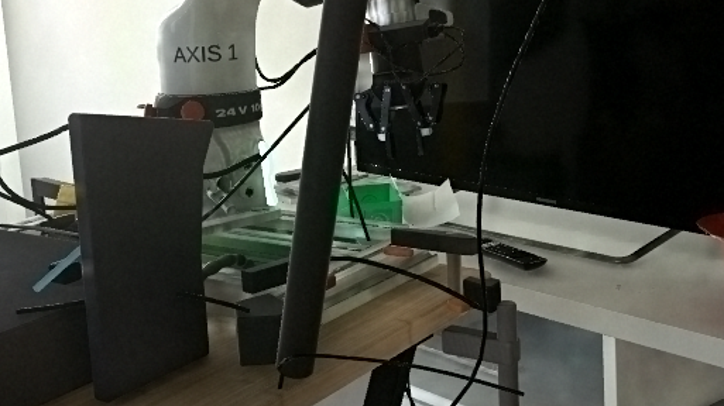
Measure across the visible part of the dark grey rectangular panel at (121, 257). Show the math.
Real span ≈ 23.2 cm
Edges: (118, 397), (125, 115)
Span in the image = sqrt((125 - 118)^2 + (397 - 115)^2) = 282 px
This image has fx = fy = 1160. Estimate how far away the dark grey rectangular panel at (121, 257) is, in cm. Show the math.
Distance from the camera = focal length * real span / span in the image = 1160 * 23.2 / 282 = 95.4 cm
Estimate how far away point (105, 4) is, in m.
3.286
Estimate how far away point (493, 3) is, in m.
1.868
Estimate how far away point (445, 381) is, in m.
1.765
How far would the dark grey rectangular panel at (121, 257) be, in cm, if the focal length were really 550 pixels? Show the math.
Distance from the camera = focal length * real span / span in the image = 550 * 23.2 / 282 = 45.2 cm
